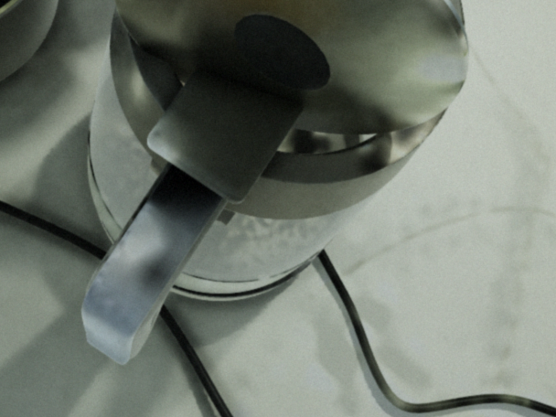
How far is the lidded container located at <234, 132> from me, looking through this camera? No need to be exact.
29 centimetres

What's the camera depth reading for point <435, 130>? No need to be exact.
58 centimetres

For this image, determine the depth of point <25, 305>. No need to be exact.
50 centimetres

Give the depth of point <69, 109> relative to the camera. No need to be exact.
53 centimetres

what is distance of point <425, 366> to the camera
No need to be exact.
54 centimetres

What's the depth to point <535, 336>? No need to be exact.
56 centimetres

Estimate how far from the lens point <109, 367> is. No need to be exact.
51 centimetres

